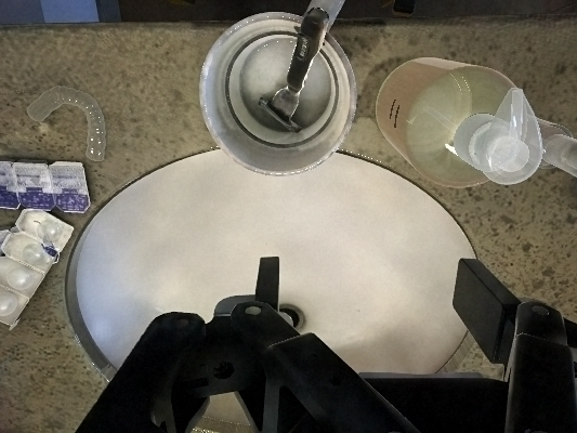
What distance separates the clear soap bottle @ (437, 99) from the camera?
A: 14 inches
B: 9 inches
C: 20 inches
B
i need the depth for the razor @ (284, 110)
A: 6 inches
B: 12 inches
B
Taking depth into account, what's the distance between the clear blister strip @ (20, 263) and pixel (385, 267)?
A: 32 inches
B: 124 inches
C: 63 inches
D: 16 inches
D
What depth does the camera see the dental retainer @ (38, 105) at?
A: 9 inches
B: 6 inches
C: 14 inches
C
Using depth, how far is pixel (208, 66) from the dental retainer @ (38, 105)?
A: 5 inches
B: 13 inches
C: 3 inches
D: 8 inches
D
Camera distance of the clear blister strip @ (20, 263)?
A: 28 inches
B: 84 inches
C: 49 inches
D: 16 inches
D
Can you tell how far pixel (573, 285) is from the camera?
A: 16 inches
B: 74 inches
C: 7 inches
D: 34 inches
A
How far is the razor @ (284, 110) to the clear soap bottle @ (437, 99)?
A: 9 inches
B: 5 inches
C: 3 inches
B
